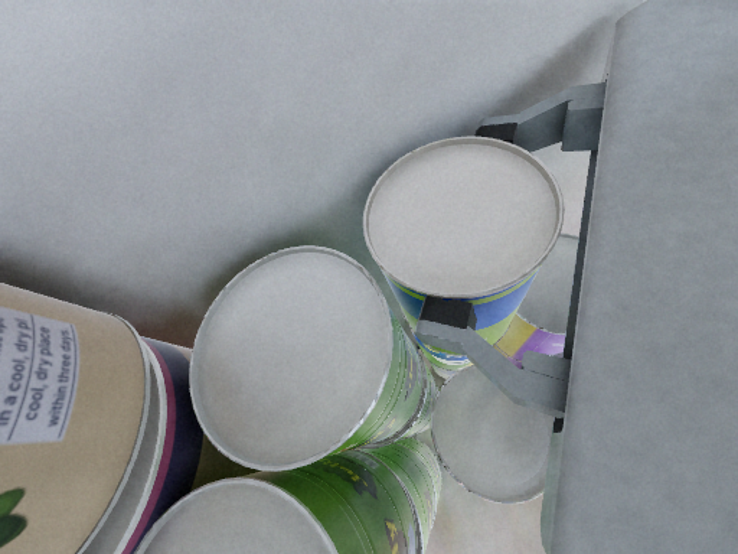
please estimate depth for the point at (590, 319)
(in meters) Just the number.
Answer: 0.078
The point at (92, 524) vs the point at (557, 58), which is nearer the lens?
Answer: point at (92, 524)
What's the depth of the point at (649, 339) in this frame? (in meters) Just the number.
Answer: 0.071
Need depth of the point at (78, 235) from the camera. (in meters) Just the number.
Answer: 0.108
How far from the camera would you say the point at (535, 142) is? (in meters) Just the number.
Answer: 0.135
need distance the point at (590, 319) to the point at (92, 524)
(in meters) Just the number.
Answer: 0.159
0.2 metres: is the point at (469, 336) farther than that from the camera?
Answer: Nope.
